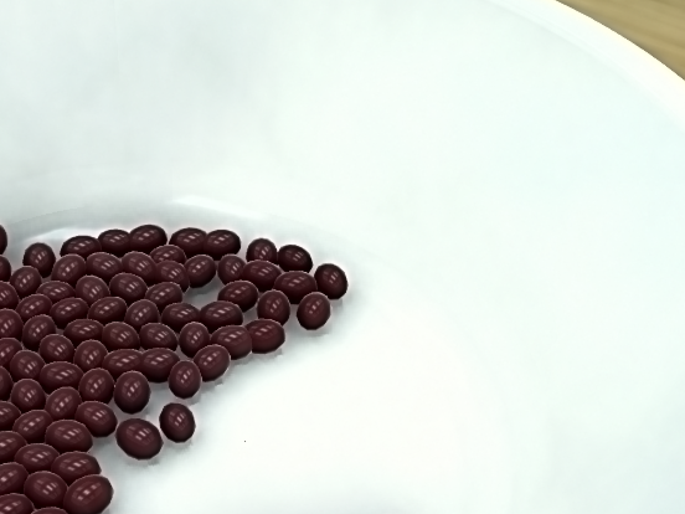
[request] What distance is the spot at (204, 510) from the camera at? Use millimetres.
[reply] 159 mm.
[request] Estimate how far from the lens the red beans at (94, 368) is. Use millimetres.
[reply] 173 mm.
[request] Length of the straight line joining the spot at (472, 308) and the red beans at (94, 368)? Use millimetres.
[reply] 58 mm.
[request] what is distance between the spot at (204, 510) and the spot at (508, 134)
Use millimetres.
[reply] 72 mm.
